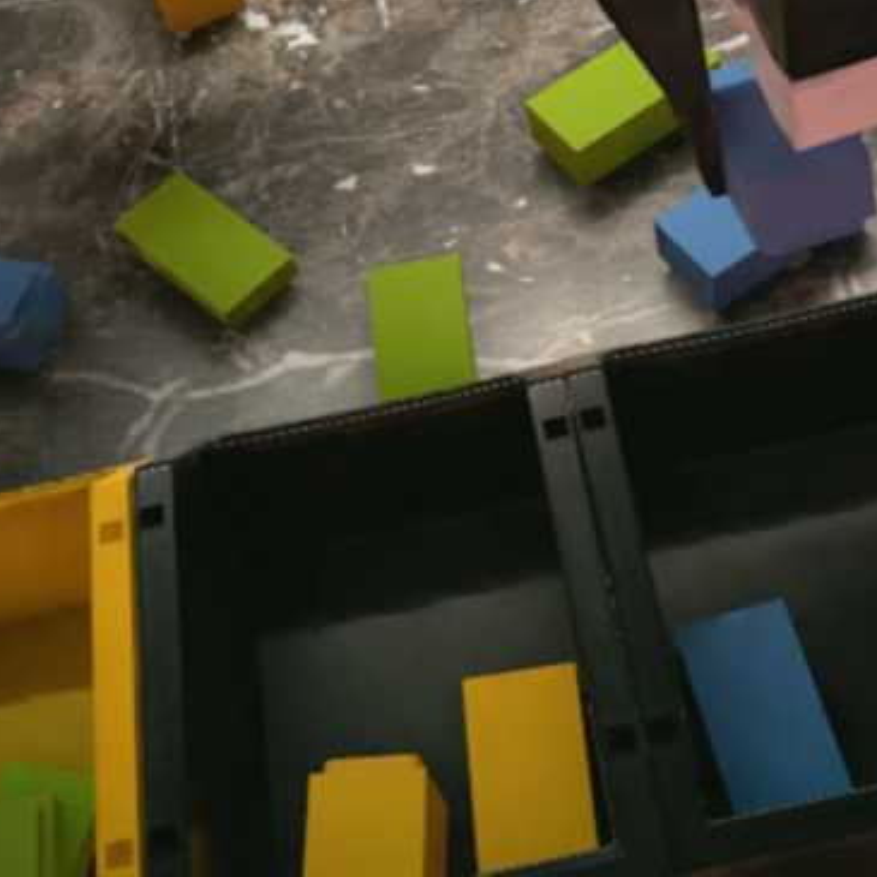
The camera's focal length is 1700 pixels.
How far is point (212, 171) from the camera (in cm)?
62.9
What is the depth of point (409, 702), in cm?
49.3
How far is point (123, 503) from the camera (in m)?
0.45
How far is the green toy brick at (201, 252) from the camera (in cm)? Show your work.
Actual size ≈ 3.3 cm
Edge pixels: (176, 285), (234, 211)
Apparent size = √((234 − 176)² + (285 − 211)²) = 94 px
Distance from the camera = focal length × actual size ÷ apparent size = 1700 × 3.3 ÷ 94 = 59.7 cm
